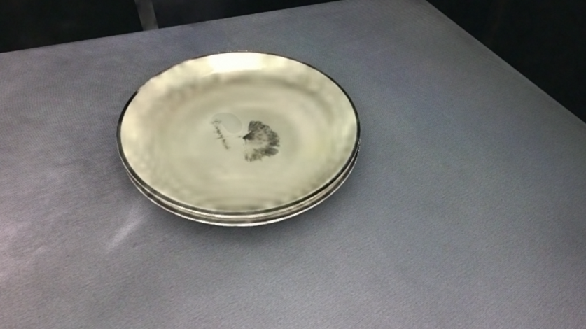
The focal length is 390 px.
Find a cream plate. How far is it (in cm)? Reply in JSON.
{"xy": [275, 124], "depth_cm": 33.3}
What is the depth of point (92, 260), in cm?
25.2
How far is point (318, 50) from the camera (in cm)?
44.2
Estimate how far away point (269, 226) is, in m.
0.284
